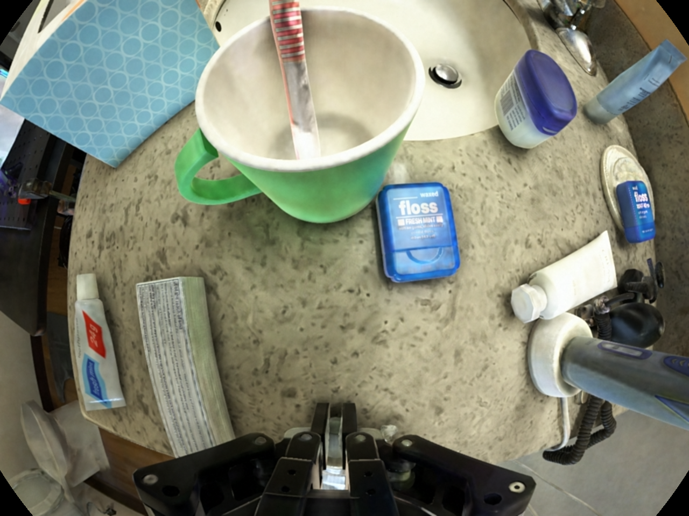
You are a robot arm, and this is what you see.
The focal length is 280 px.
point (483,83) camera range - 31.1 cm
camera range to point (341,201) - 11.1 cm
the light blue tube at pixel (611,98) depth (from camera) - 12.8 cm
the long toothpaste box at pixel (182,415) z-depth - 11.6 cm
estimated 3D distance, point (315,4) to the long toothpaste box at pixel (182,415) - 51.0 cm
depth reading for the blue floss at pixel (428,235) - 13.8 cm
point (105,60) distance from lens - 8.6 cm
